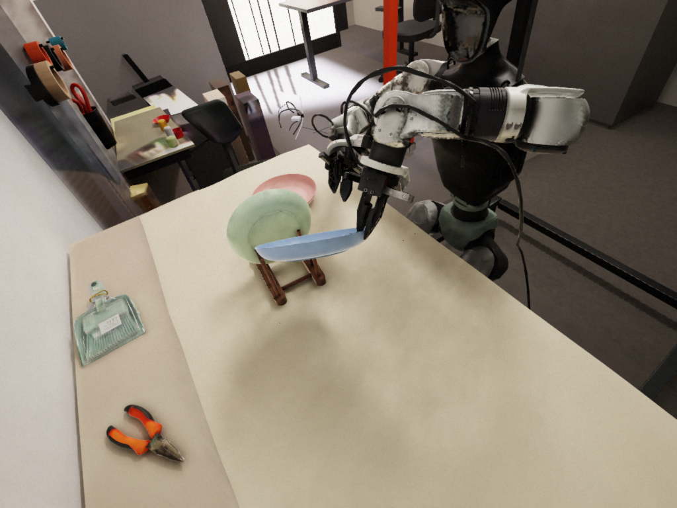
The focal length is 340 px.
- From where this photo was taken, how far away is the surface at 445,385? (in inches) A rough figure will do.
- 22 inches
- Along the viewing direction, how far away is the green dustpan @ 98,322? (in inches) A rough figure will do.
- 29 inches
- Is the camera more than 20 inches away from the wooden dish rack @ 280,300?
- yes
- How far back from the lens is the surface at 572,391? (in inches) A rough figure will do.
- 21 inches
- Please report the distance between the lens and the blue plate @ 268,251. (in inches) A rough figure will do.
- 20 inches
